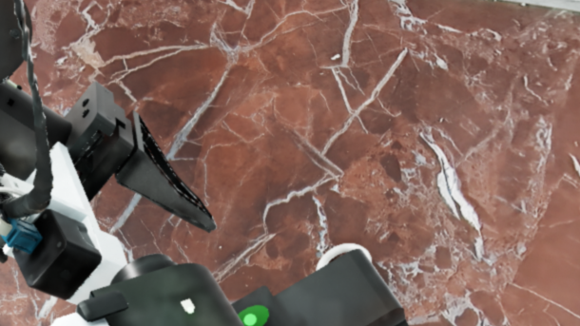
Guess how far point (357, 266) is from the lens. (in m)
0.564

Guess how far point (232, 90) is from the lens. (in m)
0.967

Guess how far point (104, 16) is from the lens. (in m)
1.004

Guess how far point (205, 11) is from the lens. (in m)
1.018

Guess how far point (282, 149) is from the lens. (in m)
0.934

